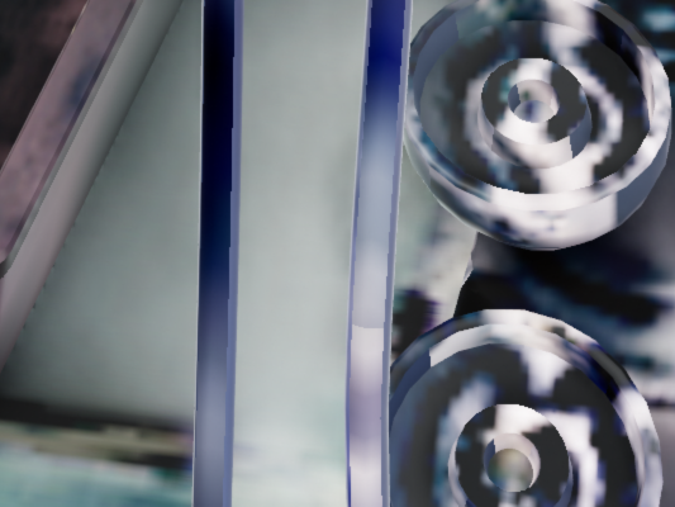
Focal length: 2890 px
Query: What depth does the camera see point (529, 137) at?
Result: 0.526 metres.
Query: What depth does the camera see point (670, 155) at?
Result: 0.551 metres.
Query: Depth of point (600, 69) from the viewer?
Result: 0.540 metres.
Query: So how far is point (574, 317) from point (110, 77)?
Result: 0.095 metres.
